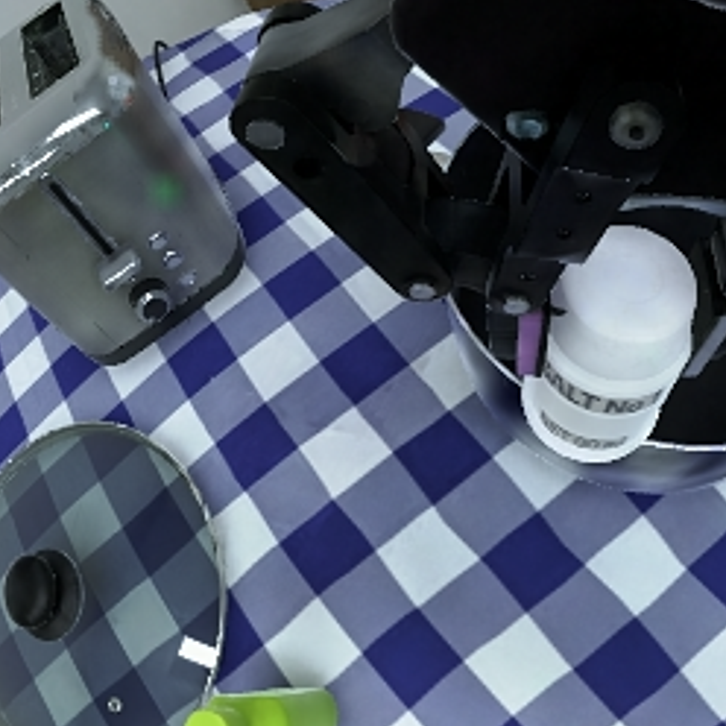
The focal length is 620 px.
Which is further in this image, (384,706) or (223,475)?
(223,475)

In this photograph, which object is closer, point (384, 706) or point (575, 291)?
point (575, 291)

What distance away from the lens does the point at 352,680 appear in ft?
1.032

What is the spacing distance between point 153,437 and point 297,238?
0.175 metres

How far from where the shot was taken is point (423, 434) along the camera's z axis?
36.7 centimetres

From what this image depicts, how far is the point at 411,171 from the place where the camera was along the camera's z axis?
0.347 ft

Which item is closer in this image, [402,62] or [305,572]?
[402,62]

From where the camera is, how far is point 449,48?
2.72 inches

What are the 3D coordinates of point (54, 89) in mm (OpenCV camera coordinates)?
(-183, -158, 309)

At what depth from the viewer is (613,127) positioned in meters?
0.065

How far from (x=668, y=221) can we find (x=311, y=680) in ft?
1.241

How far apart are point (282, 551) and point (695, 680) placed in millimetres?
249

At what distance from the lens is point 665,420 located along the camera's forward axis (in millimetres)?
330

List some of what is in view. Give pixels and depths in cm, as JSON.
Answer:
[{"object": "silver toaster", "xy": [45, 171], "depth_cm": 30.6}, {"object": "glass pot lid", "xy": [80, 589], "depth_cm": 34.3}]

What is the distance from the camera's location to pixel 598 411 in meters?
0.144

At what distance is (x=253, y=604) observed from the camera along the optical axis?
34.7 cm

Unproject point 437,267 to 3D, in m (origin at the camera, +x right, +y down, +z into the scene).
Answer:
(0.013, -0.017, 0.111)

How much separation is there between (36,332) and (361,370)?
300mm
